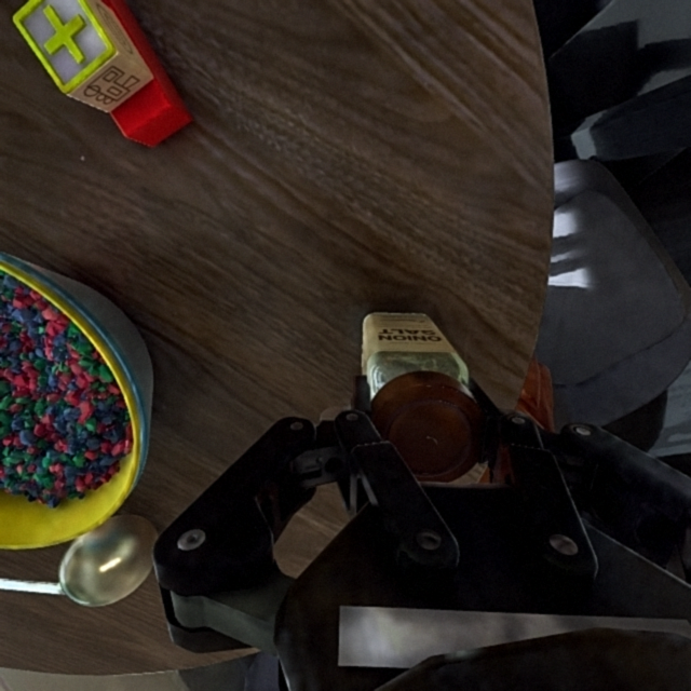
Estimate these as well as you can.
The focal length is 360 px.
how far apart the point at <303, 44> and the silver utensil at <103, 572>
approx. 14.1 inches
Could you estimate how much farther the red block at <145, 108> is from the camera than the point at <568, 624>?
approx. 4.5 inches
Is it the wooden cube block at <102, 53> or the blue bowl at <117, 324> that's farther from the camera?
the blue bowl
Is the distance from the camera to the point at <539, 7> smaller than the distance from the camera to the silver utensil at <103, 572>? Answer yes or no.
no
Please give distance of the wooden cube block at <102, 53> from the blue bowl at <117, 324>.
approx. 4.8 inches
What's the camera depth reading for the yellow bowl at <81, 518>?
approx. 8.3 inches
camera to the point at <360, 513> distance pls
approx. 3.4 inches
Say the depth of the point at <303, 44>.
approx. 7.4 inches
